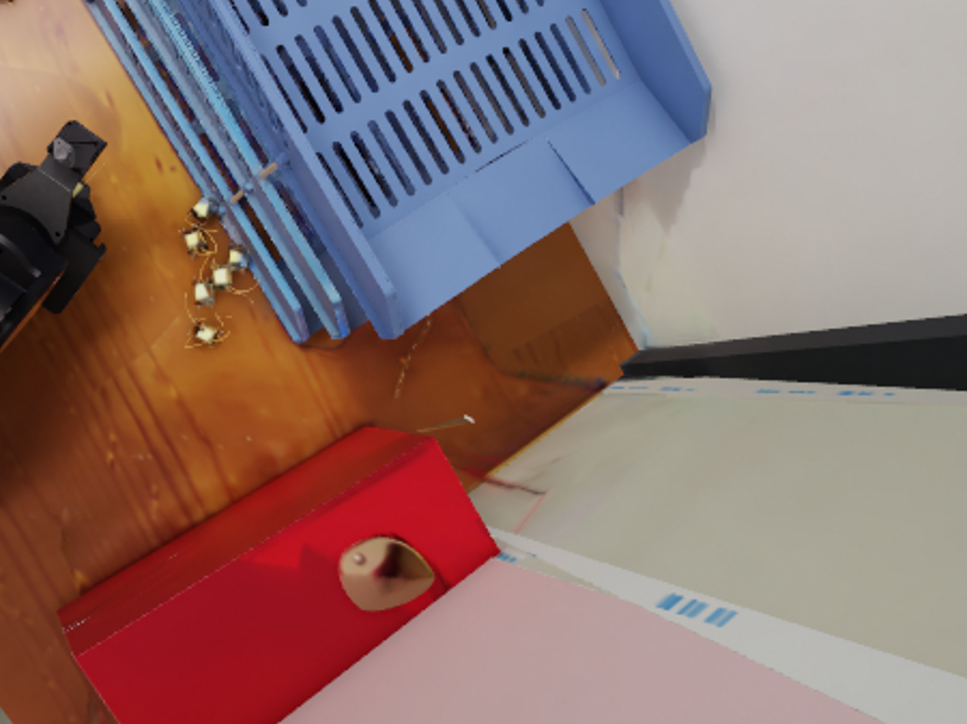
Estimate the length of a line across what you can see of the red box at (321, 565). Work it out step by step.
Actual size: about 26.9 cm
Edges: (108, 708), (456, 476)
Apparent size = sqrt((456 - 108)^2 + (708 - 476)^2) = 418 px
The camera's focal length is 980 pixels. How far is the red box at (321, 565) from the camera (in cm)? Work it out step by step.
Distance = focal length * actual size / apparent size = 980 * 26.9 / 418 = 63.1 cm
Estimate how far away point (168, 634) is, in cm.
62.8
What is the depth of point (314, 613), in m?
0.663
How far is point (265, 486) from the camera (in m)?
0.802
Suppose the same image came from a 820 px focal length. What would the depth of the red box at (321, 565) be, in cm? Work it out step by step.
Distance = focal length * actual size / apparent size = 820 * 26.9 / 418 = 52.8 cm
